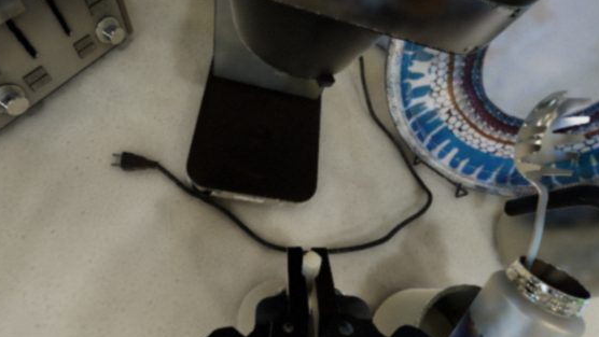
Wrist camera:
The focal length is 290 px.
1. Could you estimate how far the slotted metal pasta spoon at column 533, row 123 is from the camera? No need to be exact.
12 inches
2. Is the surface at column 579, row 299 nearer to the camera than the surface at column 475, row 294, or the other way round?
the surface at column 579, row 299
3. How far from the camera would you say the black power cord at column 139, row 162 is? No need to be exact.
14 inches
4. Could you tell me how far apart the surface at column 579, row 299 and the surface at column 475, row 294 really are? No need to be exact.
4 inches
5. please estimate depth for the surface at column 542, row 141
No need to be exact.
12 inches
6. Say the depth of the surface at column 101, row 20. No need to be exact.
14 inches
